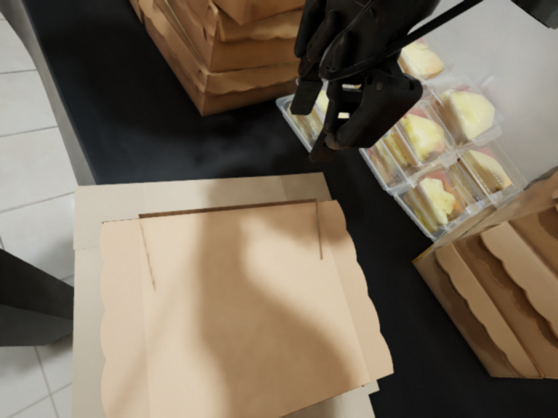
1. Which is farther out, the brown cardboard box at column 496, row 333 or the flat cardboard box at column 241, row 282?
The brown cardboard box.
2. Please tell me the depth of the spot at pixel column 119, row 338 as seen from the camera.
About 25.3 cm.
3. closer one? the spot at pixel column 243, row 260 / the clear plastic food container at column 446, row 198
The spot at pixel column 243, row 260.
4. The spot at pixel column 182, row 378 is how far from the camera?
About 25.5 cm.
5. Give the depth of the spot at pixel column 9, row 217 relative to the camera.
About 105.0 cm.
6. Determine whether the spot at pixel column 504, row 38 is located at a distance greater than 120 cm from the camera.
No.
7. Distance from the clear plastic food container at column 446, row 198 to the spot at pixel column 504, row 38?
About 27.8 cm.
